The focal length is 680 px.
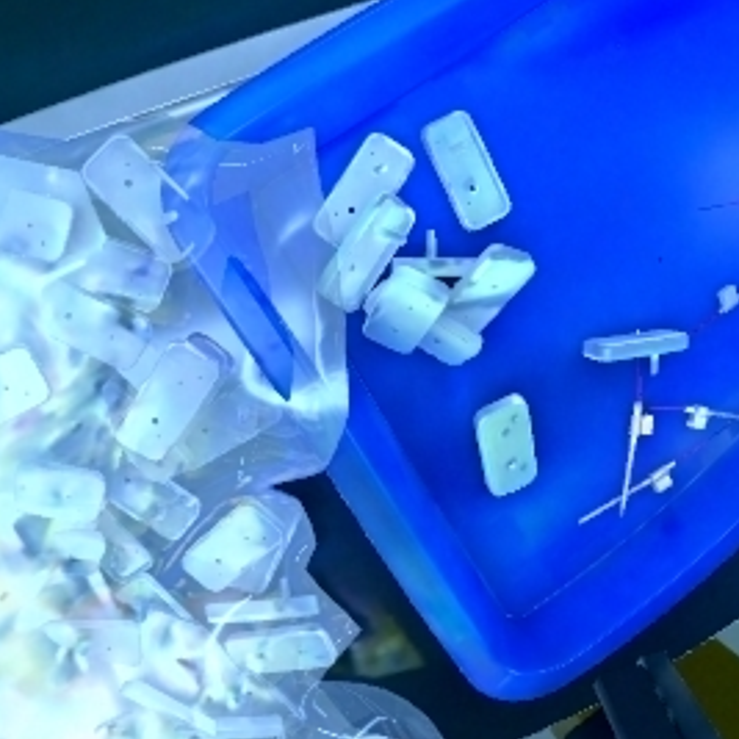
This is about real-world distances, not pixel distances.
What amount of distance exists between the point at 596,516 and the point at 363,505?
113mm

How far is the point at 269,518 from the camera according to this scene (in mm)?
237

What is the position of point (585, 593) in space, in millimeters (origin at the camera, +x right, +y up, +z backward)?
(93, -100, -278)

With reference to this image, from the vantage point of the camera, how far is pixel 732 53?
25.8 centimetres

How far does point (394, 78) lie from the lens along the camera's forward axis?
22.1 cm

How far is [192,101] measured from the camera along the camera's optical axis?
0.762 feet

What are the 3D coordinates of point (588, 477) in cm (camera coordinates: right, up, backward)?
(9.1, -4.8, -27.6)

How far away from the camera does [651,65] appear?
25.0cm

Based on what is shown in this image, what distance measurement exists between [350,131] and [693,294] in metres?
0.162

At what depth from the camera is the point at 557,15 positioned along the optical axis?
239 millimetres

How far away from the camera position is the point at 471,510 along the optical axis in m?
0.268

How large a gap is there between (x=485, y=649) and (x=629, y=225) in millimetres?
173

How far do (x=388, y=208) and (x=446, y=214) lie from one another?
25 millimetres

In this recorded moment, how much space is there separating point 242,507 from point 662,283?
186 millimetres

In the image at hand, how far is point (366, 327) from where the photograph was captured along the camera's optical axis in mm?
238

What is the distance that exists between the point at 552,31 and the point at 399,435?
0.547 feet

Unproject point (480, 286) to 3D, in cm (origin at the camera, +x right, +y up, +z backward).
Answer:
(3.7, 2.7, -22.6)

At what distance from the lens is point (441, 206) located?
0.243 m
